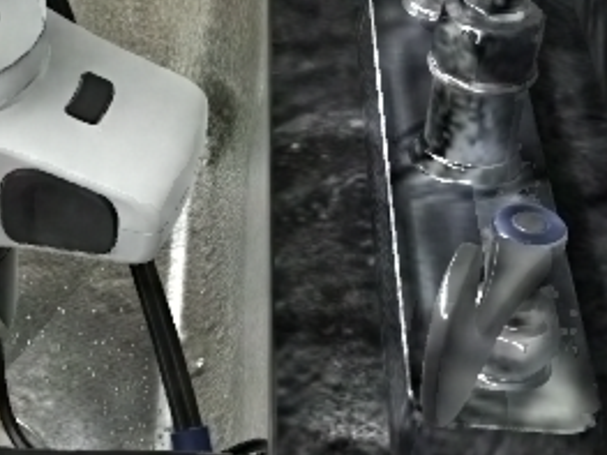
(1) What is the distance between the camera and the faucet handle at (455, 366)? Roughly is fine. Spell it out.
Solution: thirty-seven centimetres
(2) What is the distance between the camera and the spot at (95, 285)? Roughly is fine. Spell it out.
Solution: seventy-five centimetres
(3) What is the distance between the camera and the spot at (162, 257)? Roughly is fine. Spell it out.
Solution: seventy-seven centimetres
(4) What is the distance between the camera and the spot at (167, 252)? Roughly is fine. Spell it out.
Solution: seventy-seven centimetres
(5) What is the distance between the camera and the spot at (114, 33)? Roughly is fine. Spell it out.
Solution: eighty-three centimetres
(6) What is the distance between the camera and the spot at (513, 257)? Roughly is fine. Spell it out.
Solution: forty-three centimetres
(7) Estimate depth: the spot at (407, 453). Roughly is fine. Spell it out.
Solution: forty-six centimetres
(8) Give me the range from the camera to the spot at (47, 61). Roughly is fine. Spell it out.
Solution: forty-six centimetres
